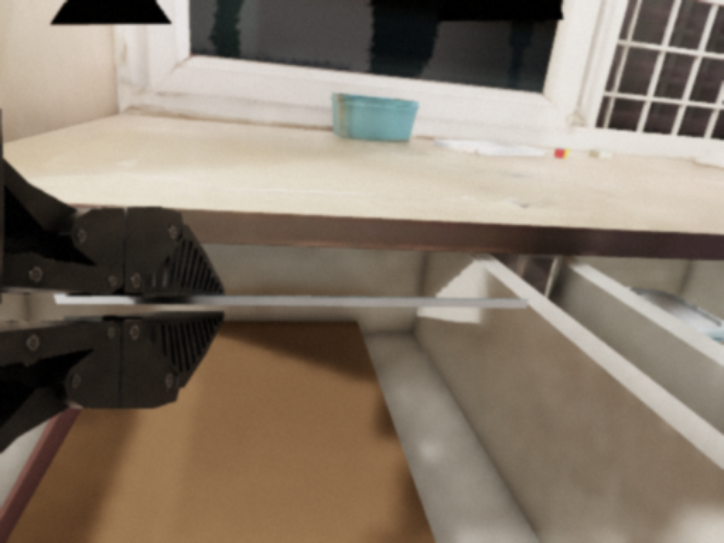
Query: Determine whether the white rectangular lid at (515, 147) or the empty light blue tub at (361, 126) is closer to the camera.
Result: The empty light blue tub
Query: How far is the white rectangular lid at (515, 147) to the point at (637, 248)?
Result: ~21.5 in
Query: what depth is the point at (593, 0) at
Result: ~33.3 in
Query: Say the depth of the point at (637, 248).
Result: ~14.2 in
